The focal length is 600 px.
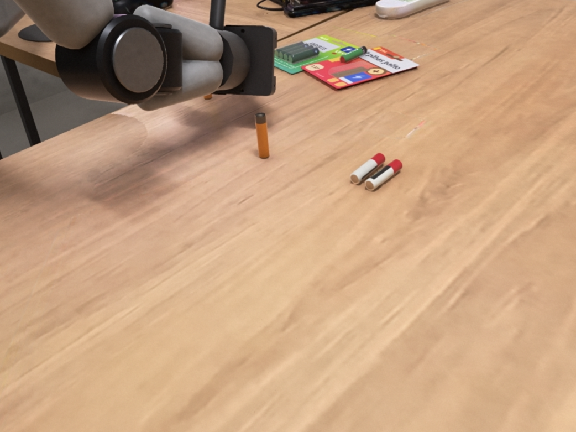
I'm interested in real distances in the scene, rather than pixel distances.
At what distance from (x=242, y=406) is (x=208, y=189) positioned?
0.236 meters

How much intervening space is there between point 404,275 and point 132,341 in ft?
0.617

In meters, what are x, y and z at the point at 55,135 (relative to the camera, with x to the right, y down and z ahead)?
(-0.917, -0.318, 2.367)

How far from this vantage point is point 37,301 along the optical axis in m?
0.424

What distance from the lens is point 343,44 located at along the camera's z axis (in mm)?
815

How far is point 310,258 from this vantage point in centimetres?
44.3

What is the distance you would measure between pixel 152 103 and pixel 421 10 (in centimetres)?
57.3

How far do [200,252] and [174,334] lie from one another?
3.33 inches

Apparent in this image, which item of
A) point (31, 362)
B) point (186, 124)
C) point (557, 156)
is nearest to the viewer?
point (31, 362)

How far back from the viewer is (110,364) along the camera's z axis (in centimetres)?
37.1

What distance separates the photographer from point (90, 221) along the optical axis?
19.76 inches

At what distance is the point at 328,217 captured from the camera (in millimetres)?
486

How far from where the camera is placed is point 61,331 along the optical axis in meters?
0.397

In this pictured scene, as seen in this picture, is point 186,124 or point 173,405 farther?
point 186,124

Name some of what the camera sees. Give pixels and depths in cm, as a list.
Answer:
- red battery pack (349, 75): 71.7 cm
- orange battery (263, 152): 56.6 cm

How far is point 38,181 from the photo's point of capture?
564 millimetres

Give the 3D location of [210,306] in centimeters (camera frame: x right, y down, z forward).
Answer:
(-5.2, 6.1, 40.8)

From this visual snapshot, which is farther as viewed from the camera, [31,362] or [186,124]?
[186,124]
